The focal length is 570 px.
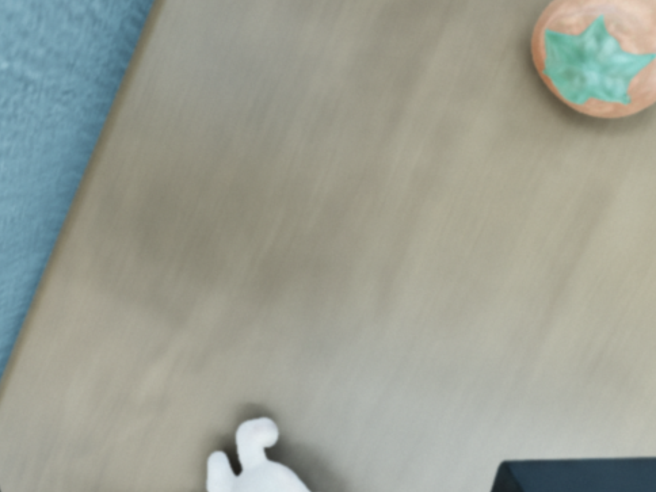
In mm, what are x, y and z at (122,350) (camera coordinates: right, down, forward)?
(-81, 41, 219)

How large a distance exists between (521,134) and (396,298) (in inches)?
2.88

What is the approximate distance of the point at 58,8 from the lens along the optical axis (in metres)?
0.163

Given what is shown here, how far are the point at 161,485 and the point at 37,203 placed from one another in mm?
121

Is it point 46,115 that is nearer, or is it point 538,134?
point 46,115

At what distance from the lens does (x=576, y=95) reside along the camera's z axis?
186mm

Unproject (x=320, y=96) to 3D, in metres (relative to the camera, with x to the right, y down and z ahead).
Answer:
(-0.003, -0.055, 0.207)

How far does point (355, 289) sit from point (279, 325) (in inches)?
1.26

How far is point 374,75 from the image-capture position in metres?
0.206

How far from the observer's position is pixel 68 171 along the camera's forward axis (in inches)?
8.62

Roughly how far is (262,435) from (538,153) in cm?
14.2

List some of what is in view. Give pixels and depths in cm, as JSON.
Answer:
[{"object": "toy fruit", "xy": [629, 57], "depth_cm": 17.1}]

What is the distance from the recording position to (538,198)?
8.34 inches

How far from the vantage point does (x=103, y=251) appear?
21.4 centimetres

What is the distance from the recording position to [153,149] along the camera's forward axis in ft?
0.688

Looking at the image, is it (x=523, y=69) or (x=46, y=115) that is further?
(x=523, y=69)

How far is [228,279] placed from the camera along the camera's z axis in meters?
0.216
